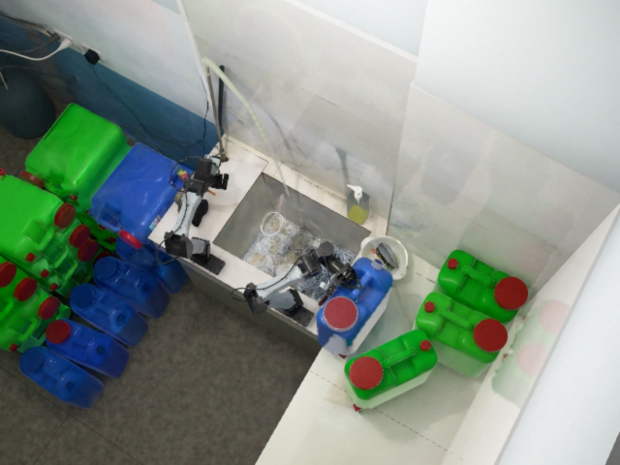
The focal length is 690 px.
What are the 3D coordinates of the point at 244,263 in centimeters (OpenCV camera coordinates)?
(-29.1, 14.0, 308.3)

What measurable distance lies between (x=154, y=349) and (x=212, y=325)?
1.128 feet

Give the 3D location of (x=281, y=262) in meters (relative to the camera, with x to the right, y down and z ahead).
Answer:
(-0.144, 0.149, 3.487)

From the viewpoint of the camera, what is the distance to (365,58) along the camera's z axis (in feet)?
7.024

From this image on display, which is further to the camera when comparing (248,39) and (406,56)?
(248,39)

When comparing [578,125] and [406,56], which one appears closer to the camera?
[578,125]

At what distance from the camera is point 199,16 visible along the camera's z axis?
250.2 centimetres

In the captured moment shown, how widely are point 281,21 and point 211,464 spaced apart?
2384 mm

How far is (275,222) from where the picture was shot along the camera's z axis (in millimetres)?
3569

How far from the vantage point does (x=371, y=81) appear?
223.4 centimetres

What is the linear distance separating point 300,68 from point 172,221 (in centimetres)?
109.9

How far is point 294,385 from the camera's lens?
3.754 metres

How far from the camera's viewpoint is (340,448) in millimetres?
2777

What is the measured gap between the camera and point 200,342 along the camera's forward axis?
386.3 centimetres

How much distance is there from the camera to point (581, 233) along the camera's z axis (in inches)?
82.97

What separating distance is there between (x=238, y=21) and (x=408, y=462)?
1.791 m

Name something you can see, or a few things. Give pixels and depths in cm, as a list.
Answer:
- blue jug (124, 192): 316.7 cm
- red jug lid (337, 319): 250.6 cm
- green jug (88, 144): 324.3 cm

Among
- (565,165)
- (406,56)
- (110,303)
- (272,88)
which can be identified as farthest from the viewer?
(110,303)
